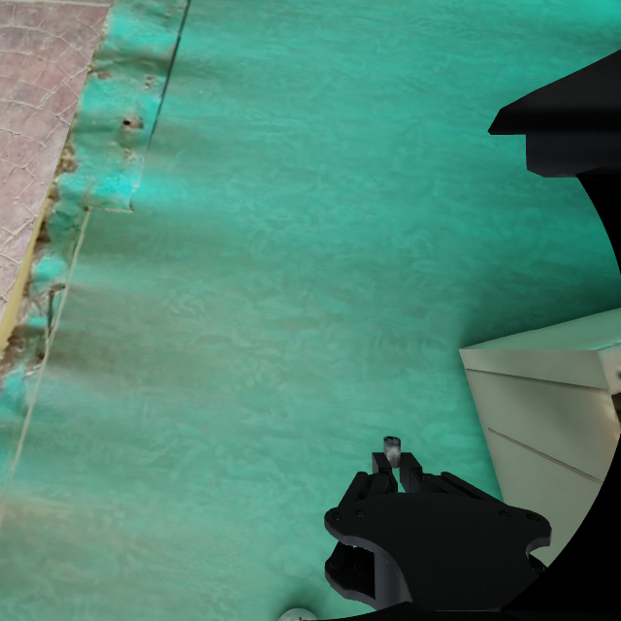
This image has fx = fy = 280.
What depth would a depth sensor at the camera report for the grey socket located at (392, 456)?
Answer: 17.4 centimeters
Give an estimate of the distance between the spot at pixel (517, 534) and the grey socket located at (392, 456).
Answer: 7.4 centimeters
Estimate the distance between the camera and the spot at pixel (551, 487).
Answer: 16.2 centimeters
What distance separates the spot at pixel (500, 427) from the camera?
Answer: 19.9 centimeters
